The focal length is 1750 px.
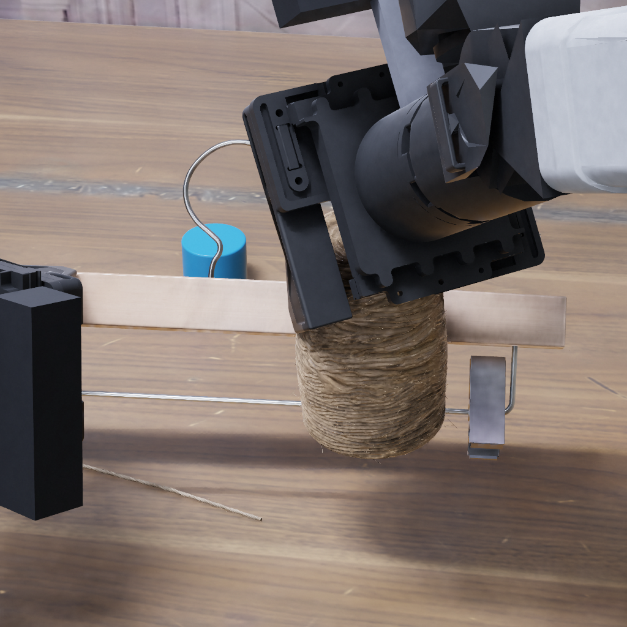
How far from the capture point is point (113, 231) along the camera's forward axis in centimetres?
115.0

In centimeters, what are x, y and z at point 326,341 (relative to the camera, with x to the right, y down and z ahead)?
(0.6, 1.3, 80.6)

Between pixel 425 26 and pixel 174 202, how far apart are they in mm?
549

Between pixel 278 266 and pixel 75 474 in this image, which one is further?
pixel 278 266

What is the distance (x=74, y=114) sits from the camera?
129.2 cm

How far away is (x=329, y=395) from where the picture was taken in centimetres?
81.8

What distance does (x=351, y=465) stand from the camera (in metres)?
0.942

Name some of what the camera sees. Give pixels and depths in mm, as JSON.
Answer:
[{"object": "thin thread", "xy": [149, 484], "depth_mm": 927}]

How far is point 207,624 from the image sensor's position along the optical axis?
2.757ft

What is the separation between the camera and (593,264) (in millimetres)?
1112

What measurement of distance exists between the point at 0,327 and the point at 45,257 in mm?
421

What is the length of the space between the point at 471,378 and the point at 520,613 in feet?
0.388

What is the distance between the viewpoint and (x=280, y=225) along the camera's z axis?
744 millimetres

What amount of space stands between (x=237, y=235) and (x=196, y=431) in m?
0.161

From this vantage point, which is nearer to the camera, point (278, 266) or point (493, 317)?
point (493, 317)

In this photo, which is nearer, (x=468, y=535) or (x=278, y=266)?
(x=468, y=535)

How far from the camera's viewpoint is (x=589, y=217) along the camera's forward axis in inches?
45.75

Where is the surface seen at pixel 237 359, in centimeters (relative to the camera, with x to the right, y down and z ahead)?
(-4.4, 2.7, 102.6)
